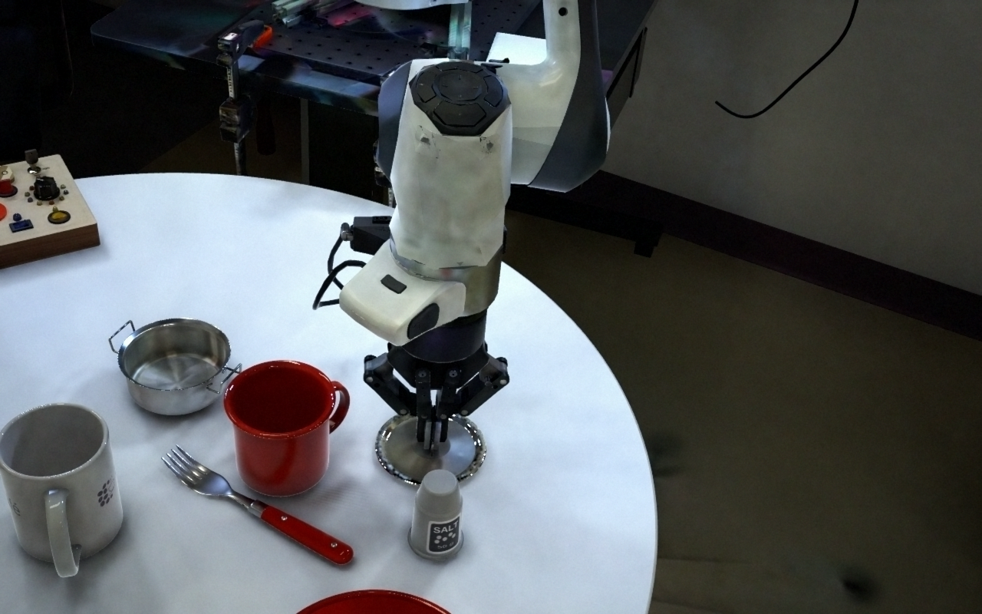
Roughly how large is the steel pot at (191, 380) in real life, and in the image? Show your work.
Physical size ≈ 10.0 cm
Edges: (126, 380), (227, 339)
Size in the image = √((227 - 126)² + (380 - 339)²) = 109 px
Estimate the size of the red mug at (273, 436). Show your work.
Physical size ≈ 11.4 cm
Edges: (254, 490), (300, 362)
Size in the image = √((300 - 254)² + (490 - 362)²) = 136 px
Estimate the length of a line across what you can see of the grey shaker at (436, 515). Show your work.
Physical size ≈ 4.0 cm
Edges: (412, 515), (461, 515)
Size in the image = 461 - 412 = 49 px
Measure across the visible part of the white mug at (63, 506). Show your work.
Physical size ≈ 13.6 cm
Edges: (46, 404), (75, 574)
Size in the image = √((75 - 46)² + (574 - 404)²) = 172 px
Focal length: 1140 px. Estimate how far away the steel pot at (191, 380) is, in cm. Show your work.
Depth = focal length × physical size / size in the image = 1140 × 10.0 / 109 = 104.6 cm
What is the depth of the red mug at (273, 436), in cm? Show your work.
Depth = focal length × physical size / size in the image = 1140 × 11.4 / 136 = 95.6 cm
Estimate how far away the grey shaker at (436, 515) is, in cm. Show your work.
Depth = focal length × physical size / size in the image = 1140 × 4.0 / 49 = 93.1 cm
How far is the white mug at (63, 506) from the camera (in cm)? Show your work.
Depth = focal length × physical size / size in the image = 1140 × 13.6 / 172 = 90.1 cm
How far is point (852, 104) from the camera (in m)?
2.280
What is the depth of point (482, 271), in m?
0.856
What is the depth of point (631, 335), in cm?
233.2
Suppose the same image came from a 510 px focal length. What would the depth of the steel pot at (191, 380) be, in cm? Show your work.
Depth = focal length × physical size / size in the image = 510 × 10.0 / 109 = 46.8 cm
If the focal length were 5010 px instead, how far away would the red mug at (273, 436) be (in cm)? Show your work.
Depth = focal length × physical size / size in the image = 5010 × 11.4 / 136 = 420.0 cm
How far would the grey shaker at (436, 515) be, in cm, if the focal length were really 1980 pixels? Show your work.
Depth = focal length × physical size / size in the image = 1980 × 4.0 / 49 = 161.6 cm
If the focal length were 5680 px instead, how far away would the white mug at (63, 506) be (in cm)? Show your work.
Depth = focal length × physical size / size in the image = 5680 × 13.6 / 172 = 449.1 cm
